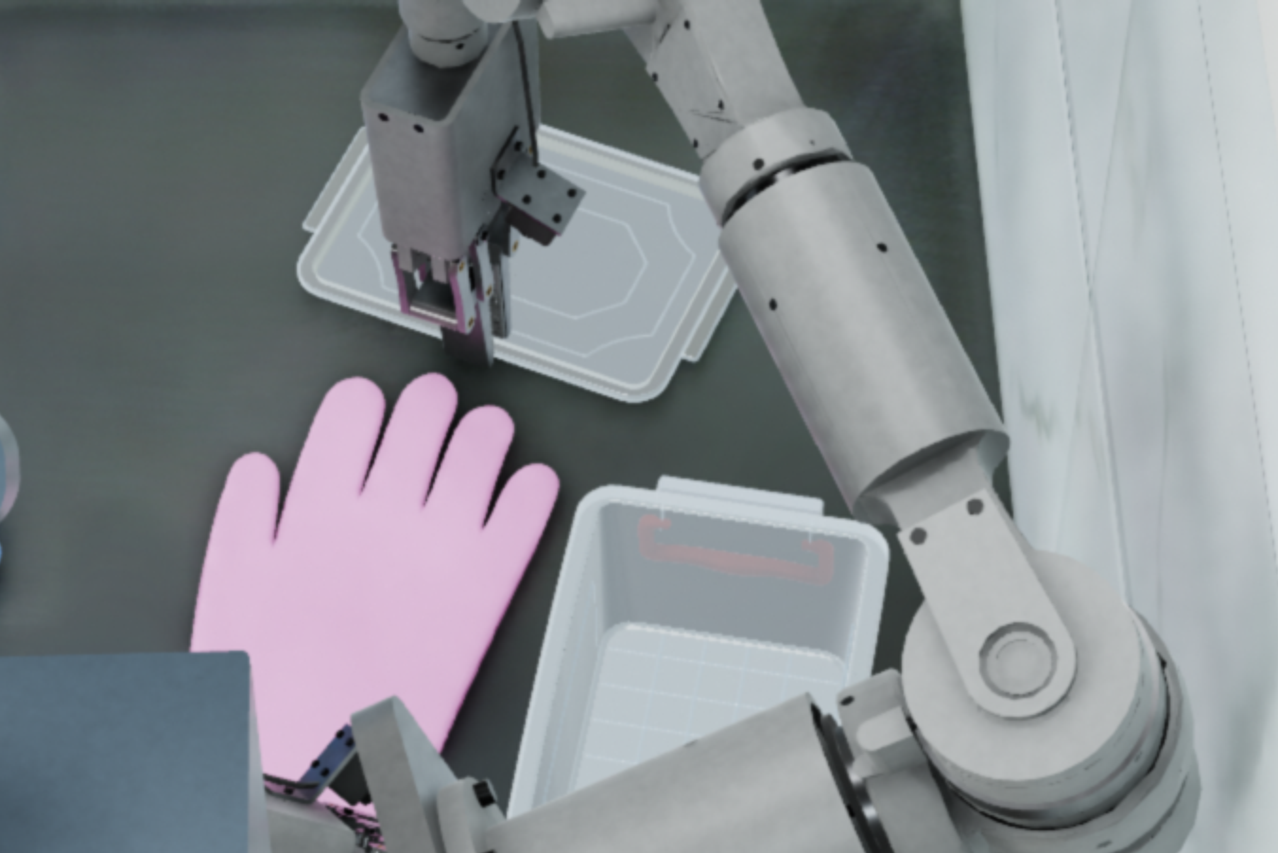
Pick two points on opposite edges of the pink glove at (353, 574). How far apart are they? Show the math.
Physical size ≈ 14.3 cm
Edges: (217, 511), (489, 637)
Apparent size = √((489 - 217)² + (637 - 511)²) = 300 px
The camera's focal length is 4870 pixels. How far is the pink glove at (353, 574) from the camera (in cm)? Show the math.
Depth = focal length × physical size / apparent size = 4870 × 14.3 / 300 = 232.1 cm
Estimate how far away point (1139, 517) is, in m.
1.808
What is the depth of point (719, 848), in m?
1.532
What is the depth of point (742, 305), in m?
2.317
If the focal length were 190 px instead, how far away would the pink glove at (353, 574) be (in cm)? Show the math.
Depth = focal length × physical size / apparent size = 190 × 14.3 / 300 = 9.1 cm
